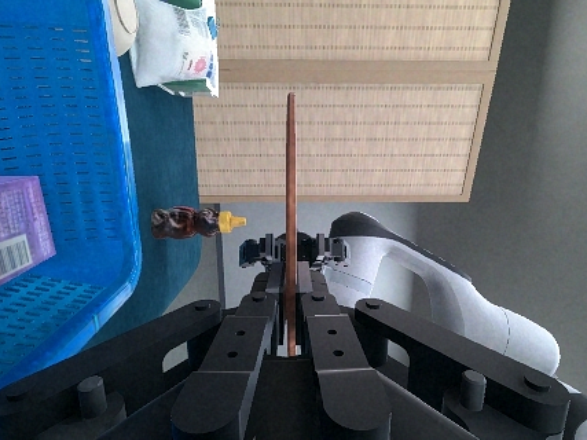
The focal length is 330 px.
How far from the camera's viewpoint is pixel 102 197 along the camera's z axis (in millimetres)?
297

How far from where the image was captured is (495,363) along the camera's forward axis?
0.263 ft

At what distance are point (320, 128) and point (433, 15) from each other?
51.9 centimetres

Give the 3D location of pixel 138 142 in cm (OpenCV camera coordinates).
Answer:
(-24.9, -12.5, 54.4)

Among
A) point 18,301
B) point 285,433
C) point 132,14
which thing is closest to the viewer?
point 285,433

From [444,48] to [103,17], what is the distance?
1179 millimetres

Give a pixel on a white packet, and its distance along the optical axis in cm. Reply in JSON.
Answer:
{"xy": [171, 41], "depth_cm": 52.5}

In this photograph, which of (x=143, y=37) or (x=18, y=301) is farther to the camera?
(x=143, y=37)

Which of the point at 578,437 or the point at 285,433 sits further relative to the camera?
the point at 578,437

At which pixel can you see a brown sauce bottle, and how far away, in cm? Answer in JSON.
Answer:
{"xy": [208, 226], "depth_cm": 59.0}

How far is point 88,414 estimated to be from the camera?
76mm

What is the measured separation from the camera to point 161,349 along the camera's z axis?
93 mm

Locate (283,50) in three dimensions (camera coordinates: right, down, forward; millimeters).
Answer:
(-32, -579, 1138)

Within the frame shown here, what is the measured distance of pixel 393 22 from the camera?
3.619ft

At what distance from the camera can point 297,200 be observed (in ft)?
4.401

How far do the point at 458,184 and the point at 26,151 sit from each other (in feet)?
4.499

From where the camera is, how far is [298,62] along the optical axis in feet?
3.759

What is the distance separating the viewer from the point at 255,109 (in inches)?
47.81

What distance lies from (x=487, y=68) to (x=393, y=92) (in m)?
0.331
